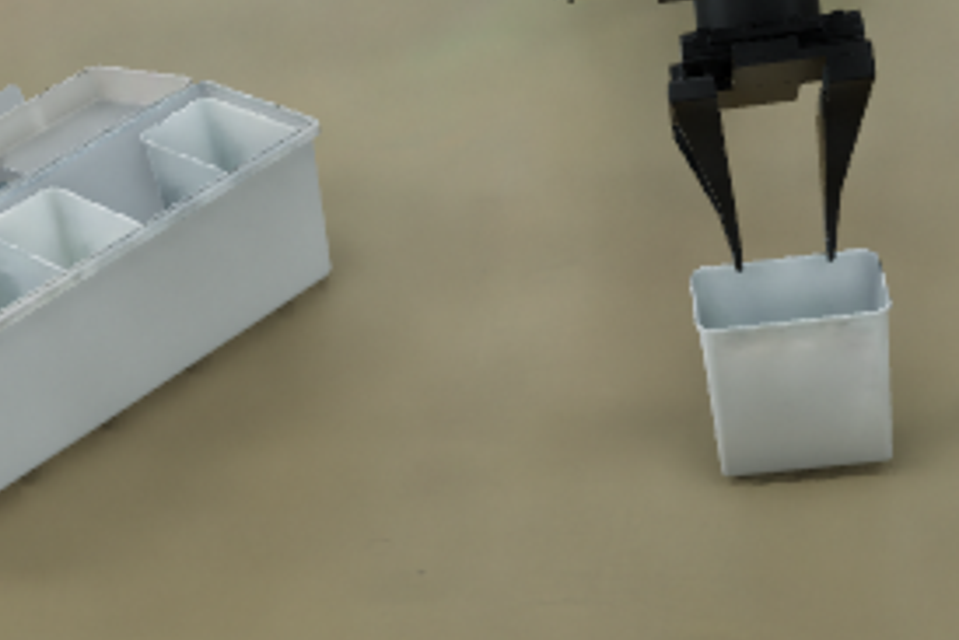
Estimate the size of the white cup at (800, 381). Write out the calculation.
Actual size ≈ 10.2 cm
Endpoints: (786, 259), (810, 468)
Apparent size = √((810 − 786)² + (468 − 259)²) = 210 px
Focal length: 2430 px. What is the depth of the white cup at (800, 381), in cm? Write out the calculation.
Distance from the camera = focal length × actual size ÷ apparent size = 2430 × 10.2 ÷ 210 = 118.0 cm
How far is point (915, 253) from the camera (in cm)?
133.4
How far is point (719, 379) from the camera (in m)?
1.16
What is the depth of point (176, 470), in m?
1.30
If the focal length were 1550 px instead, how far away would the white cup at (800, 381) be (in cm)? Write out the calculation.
Distance from the camera = focal length × actual size ÷ apparent size = 1550 × 10.2 ÷ 210 = 75.3 cm
